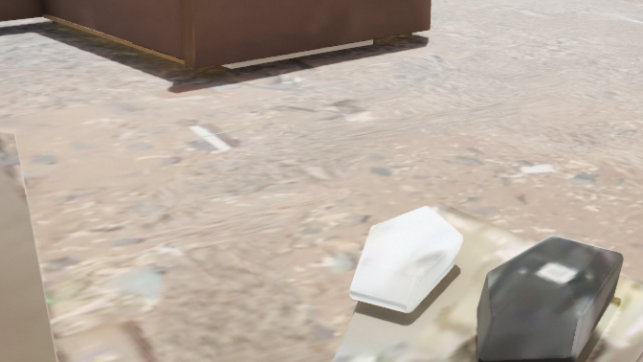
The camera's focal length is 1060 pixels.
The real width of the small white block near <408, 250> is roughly 4 centimeters.
